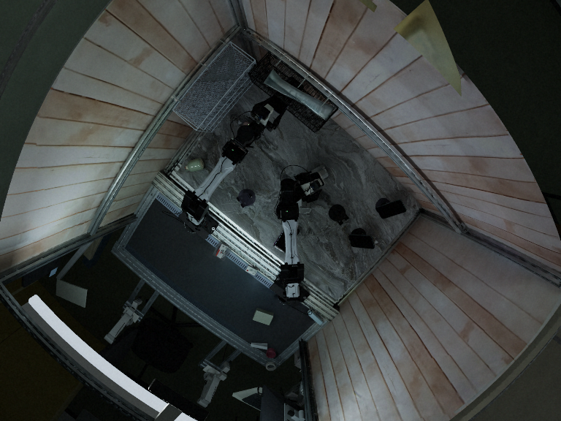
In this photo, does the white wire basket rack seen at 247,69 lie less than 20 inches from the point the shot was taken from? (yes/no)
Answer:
no
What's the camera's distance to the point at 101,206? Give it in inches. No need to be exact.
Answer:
The depth at the point at 101,206 is 37 inches.
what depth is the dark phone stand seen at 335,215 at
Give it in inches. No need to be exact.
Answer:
Seen from the camera, the dark phone stand seen at 335,215 lies at a depth of 55 inches.
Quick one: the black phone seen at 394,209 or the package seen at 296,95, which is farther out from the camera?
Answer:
For the package seen at 296,95 versus the black phone seen at 394,209, the deeper object is the black phone.
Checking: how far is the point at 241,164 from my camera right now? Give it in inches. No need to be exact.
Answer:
The camera sees the point at 241,164 at a depth of 53 inches.
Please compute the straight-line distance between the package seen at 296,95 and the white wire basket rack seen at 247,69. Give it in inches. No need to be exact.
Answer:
Between the package seen at 296,95 and the white wire basket rack seen at 247,69, the distance is 8 inches.
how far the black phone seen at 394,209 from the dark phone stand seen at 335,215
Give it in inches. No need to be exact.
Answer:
Straight-line distance, the black phone seen at 394,209 to the dark phone stand seen at 335,215: 12 inches.
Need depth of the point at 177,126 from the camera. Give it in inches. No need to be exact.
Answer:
The range from the camera to the point at 177,126 is 45 inches.
